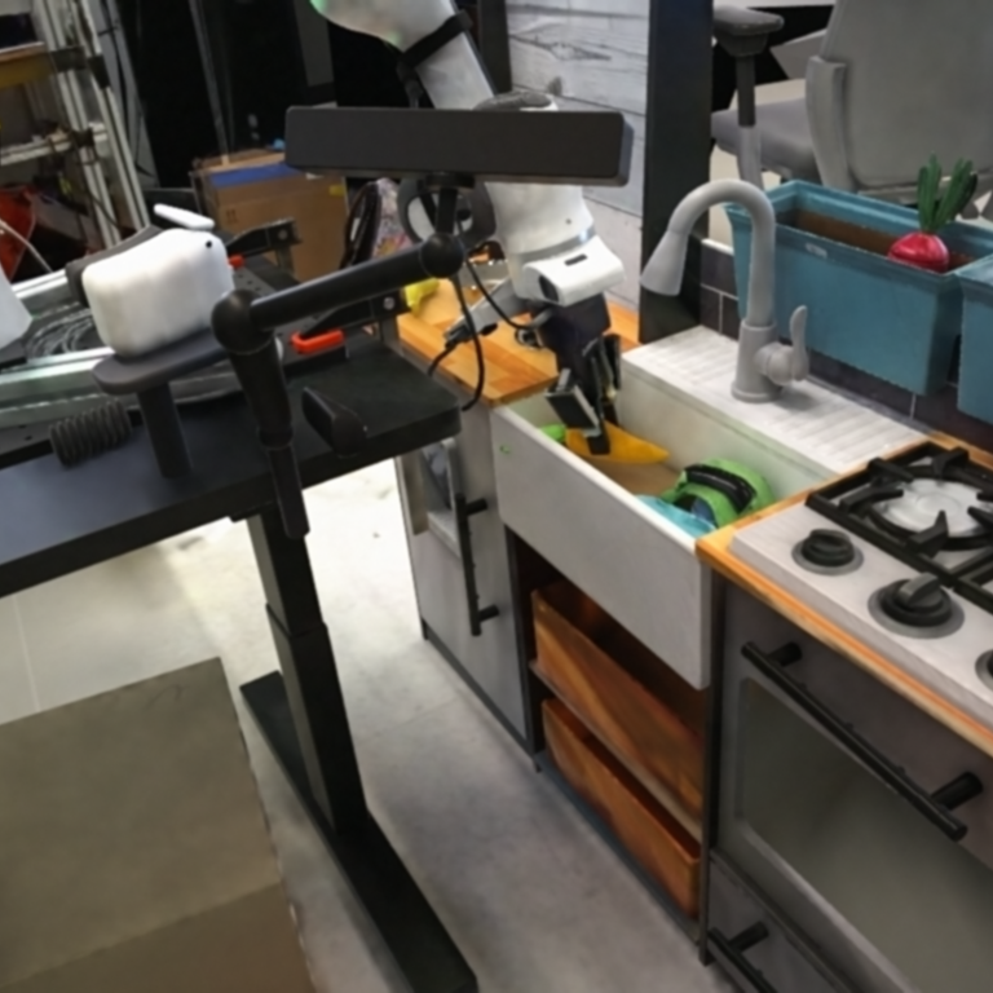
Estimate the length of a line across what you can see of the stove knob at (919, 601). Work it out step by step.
Physical size ≈ 4.5 cm
Edges: (884, 612), (948, 594)
Apparent size = √((948 - 884)² + (612 - 594)²) = 66 px
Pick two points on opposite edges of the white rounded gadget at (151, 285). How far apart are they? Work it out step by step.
Physical size ≈ 10.0 cm
Edges: (95, 323), (220, 240)
Apparent size = √((220 - 95)² + (323 - 240)²) = 150 px
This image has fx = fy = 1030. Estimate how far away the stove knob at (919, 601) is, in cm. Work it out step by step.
Distance from the camera = focal length × physical size / apparent size = 1030 × 4.5 / 66 = 70.2 cm
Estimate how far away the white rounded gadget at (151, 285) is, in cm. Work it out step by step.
Distance from the camera = focal length × physical size / apparent size = 1030 × 10.0 / 150 = 68.7 cm
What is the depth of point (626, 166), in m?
0.49
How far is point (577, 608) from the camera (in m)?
1.26
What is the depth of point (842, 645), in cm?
71.8
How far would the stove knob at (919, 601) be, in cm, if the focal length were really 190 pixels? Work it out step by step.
Distance from the camera = focal length × physical size / apparent size = 190 × 4.5 / 66 = 13.0 cm
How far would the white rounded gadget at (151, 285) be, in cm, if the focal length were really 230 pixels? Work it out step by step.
Distance from the camera = focal length × physical size / apparent size = 230 × 10.0 / 150 = 15.3 cm
